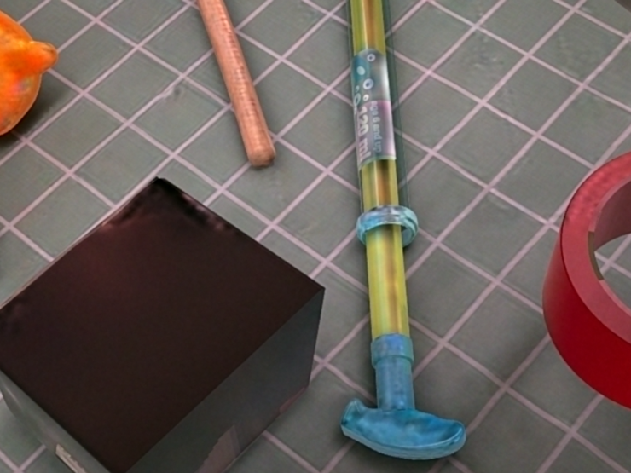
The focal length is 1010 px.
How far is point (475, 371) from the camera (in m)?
0.507
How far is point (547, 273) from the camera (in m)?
0.430
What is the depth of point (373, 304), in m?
0.508
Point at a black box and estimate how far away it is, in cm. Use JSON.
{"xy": [204, 316], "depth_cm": 42.3}
